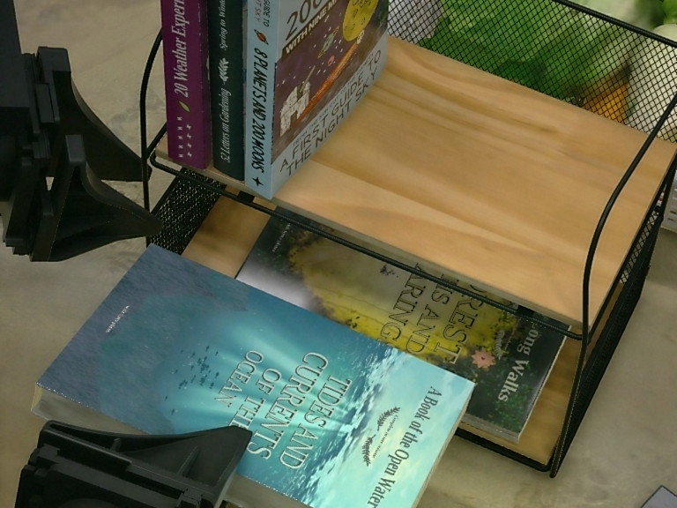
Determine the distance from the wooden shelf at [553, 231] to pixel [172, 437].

As the crow flies, the wooden shelf at [553, 231] to pixel [172, 437] is 0.268 m.

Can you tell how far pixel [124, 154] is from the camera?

Pixel [124, 154] sits 1.222 m from the camera.

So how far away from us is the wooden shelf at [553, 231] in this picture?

The estimated depth of the wooden shelf at [553, 231] from the camera is 1.161 m.

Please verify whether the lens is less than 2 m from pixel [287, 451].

yes

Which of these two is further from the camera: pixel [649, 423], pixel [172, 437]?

Comparing pixel [172, 437] and pixel [649, 423], the more distant object is pixel [649, 423].

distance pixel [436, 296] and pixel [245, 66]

Pixel [436, 296] and pixel [245, 66] are 0.273 m apart.

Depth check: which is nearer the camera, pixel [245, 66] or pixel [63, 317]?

In this photo, of pixel [245, 66] and pixel [63, 317], the one closer to the camera is pixel [245, 66].

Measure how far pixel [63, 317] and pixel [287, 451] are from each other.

The vector from pixel [63, 317] to pixel [287, 451] has a length of 0.291 m.

